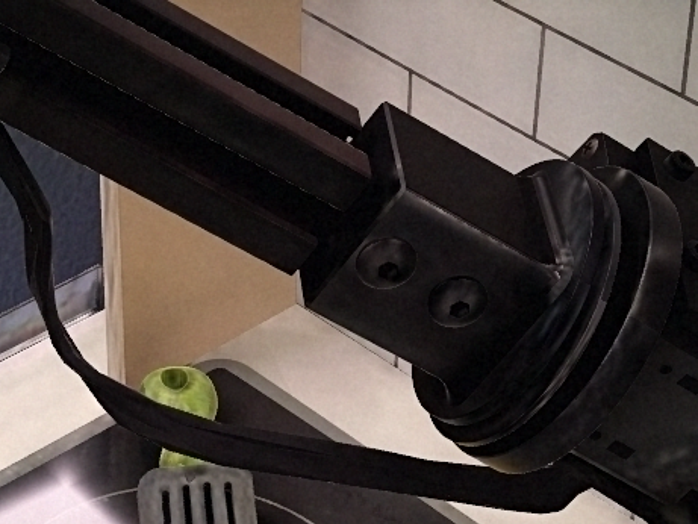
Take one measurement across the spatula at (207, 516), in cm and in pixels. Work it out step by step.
Actual size ≈ 3.4 cm
Endpoints: (139, 522), (255, 512)
Size in the image = √((255 - 139)² + (522 - 512)²) = 116 px
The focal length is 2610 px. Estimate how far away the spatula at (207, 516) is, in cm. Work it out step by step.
Depth = focal length × actual size / size in the image = 2610 × 3.4 / 116 = 76.5 cm
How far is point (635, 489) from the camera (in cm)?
40.3
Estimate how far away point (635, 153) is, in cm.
41.4
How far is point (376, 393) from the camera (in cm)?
82.5
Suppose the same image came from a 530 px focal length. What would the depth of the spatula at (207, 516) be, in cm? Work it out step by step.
Depth = focal length × actual size / size in the image = 530 × 3.4 / 116 = 15.5 cm
